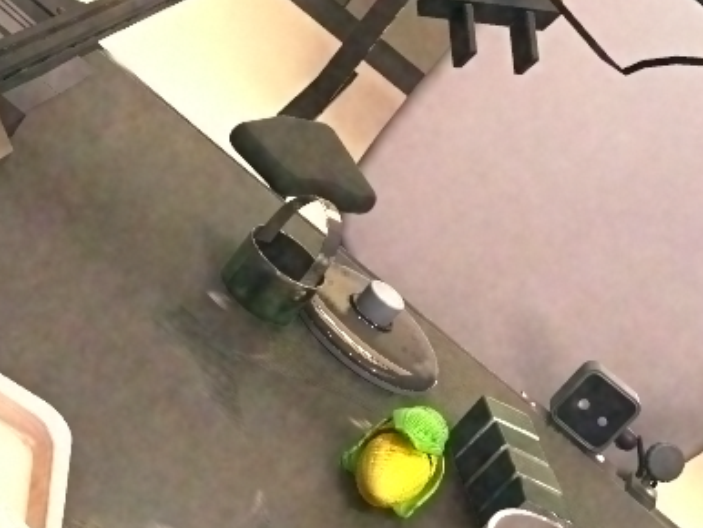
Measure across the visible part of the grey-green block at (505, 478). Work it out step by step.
True span: about 4.9 cm
Edge pixels: (468, 487), (551, 468)
Apparent span = sqrt((551 - 468)^2 + (487 - 468)^2) = 85 px
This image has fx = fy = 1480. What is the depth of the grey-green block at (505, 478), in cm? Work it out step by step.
Distance from the camera = focal length * true span / apparent span = 1480 * 4.9 / 85 = 85.3 cm
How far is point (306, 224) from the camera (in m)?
1.003
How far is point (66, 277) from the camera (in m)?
0.768
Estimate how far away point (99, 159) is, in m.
0.889
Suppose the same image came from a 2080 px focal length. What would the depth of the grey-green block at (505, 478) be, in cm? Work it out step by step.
Distance from the camera = focal length * true span / apparent span = 2080 * 4.9 / 85 = 119.9 cm
